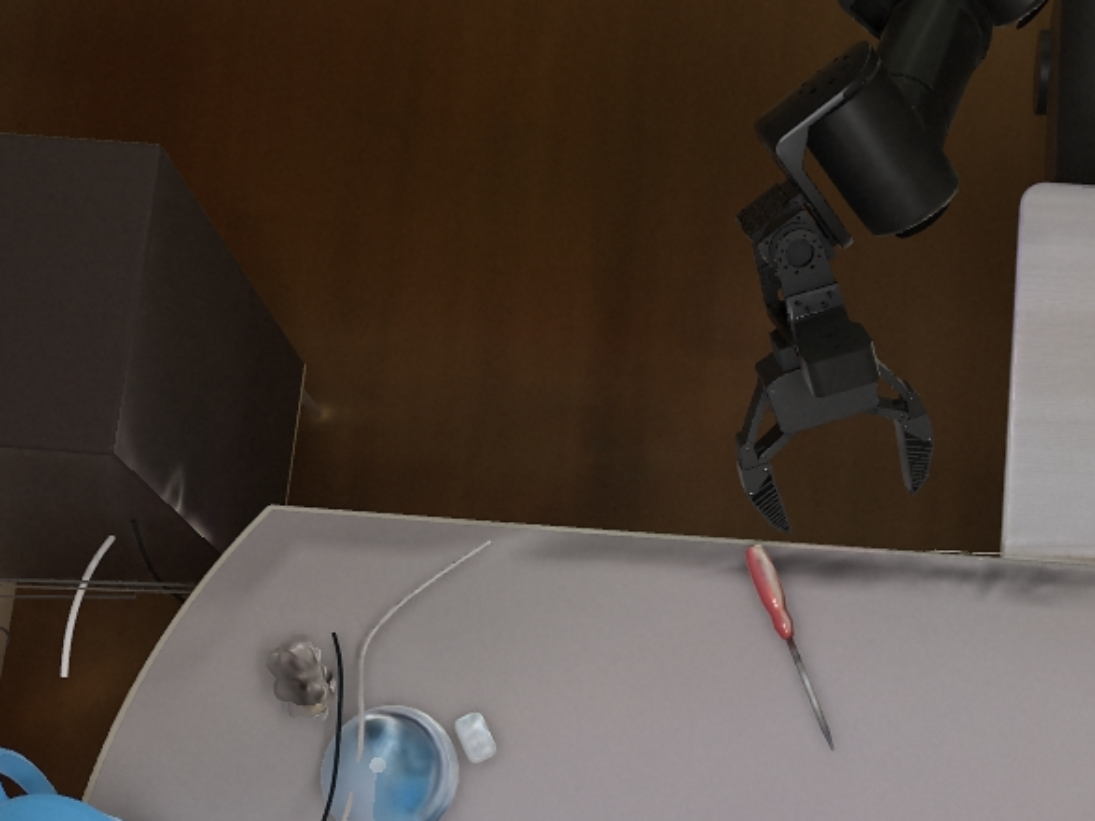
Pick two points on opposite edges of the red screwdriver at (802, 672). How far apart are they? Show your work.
Actual size ≈ 17.5 cm
Edge pixels: (752, 546), (833, 750)
Size in pixels = √((833 − 752)² + (750 − 546)²) = 219 px
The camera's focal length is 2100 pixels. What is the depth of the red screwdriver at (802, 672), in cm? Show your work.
Depth = focal length × actual size ÷ size in pixels = 2100 × 17.5 ÷ 219 = 167.8 cm
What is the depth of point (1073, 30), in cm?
231.6
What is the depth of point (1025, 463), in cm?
179.9
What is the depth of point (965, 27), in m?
1.587
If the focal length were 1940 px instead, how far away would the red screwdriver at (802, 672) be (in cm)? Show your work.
Depth = focal length × actual size ÷ size in pixels = 1940 × 17.5 ÷ 219 = 155.0 cm
